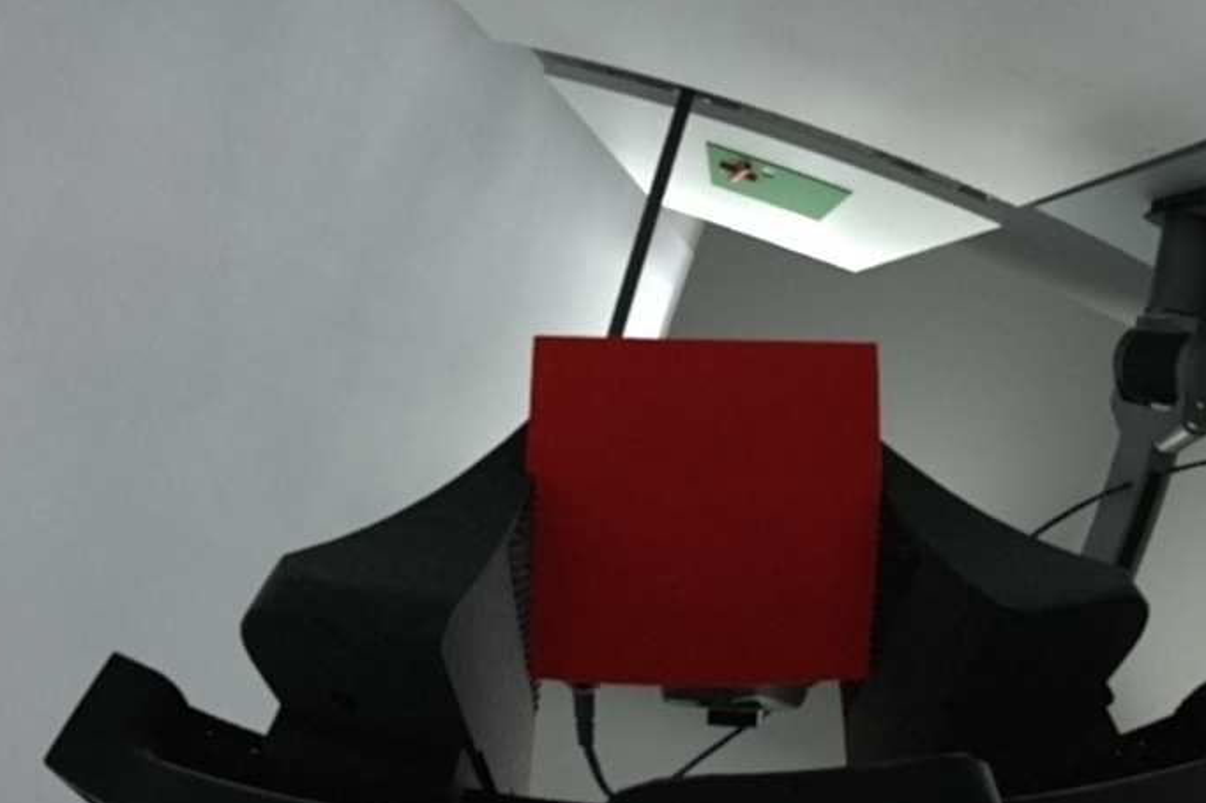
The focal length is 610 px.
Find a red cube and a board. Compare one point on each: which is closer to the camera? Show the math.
Red cube: at (647, 530), depth ≈ 7.8 cm
Board: at (814, 203), depth ≈ 94.2 cm
Comparison: 7.8 < 94.2
Closer to the camera: red cube
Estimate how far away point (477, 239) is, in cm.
80.2
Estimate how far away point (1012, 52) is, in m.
0.30
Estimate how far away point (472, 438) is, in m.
1.05
